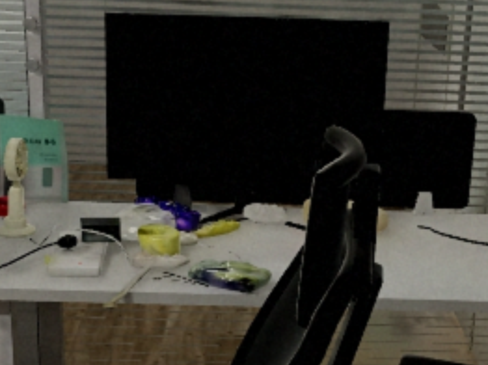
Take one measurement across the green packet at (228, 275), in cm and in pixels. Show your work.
Actual size ≈ 16.6 cm
Edges: (188, 273), (271, 278)
Apparent size = sqrt((271 - 188)^2 + (278 - 273)^2) = 83 px
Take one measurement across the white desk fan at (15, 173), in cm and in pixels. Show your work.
Actual size ≈ 21.6 cm
Edges: (15, 138), (15, 238)
Apparent size = 238 - 138 = 100 px
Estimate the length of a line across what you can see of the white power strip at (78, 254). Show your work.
Actual size ≈ 10.1 cm
Edges: (52, 254), (103, 254)
Apparent size = 103 - 52 = 51 px
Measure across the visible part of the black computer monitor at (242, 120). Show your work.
Actual size ≈ 62.1 cm
Edges: (106, 117), (383, 124)
Apparent size = sqrt((383 - 106)^2 + (124 - 117)^2) = 277 px
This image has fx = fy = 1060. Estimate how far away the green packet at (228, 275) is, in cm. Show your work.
Depth = focal length * actual size / apparent size = 1060 * 16.6 / 83 = 212.0 cm
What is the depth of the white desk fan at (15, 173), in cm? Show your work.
Depth = focal length * actual size / apparent size = 1060 * 21.6 / 100 = 229.0 cm
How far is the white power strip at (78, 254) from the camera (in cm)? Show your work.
Depth = focal length * actual size / apparent size = 1060 * 10.1 / 51 = 209.9 cm
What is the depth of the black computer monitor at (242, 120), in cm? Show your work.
Depth = focal length * actual size / apparent size = 1060 * 62.1 / 277 = 237.6 cm
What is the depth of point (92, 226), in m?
2.167
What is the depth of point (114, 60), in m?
2.313
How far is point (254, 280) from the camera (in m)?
2.018
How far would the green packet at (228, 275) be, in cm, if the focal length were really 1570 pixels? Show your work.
Depth = focal length * actual size / apparent size = 1570 * 16.6 / 83 = 314.0 cm
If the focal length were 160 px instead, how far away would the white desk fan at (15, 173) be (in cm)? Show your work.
Depth = focal length * actual size / apparent size = 160 * 21.6 / 100 = 34.6 cm
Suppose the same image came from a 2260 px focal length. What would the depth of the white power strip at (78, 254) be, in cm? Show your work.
Depth = focal length * actual size / apparent size = 2260 * 10.1 / 51 = 447.6 cm
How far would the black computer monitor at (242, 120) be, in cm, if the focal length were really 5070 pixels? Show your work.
Depth = focal length * actual size / apparent size = 5070 * 62.1 / 277 = 1136.6 cm
